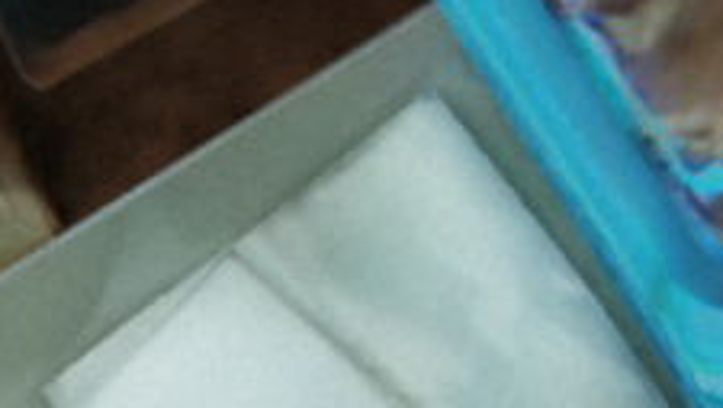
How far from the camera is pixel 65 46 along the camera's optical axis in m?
1.972

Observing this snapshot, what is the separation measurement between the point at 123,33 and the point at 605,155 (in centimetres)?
125.1

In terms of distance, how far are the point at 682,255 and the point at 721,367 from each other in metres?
0.056

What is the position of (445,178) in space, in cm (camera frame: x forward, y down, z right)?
(108.3, -1.4, 4.5)

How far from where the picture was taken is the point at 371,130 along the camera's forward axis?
1.123 meters

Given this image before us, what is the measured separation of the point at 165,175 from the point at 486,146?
0.608 ft

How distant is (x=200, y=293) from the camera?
3.514 ft

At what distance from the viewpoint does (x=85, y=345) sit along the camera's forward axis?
1.129 m

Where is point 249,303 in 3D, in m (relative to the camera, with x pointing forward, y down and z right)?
(1.066, 0.053, -0.060)

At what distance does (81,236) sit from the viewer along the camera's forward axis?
1144 millimetres

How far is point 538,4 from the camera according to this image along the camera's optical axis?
0.818m

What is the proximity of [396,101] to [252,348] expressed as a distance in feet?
0.547

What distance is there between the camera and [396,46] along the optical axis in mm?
1131

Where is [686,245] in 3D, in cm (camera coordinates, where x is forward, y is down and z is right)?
(77.8, 1.6, 12.7)

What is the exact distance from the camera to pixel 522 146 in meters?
1.103

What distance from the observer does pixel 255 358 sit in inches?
41.84
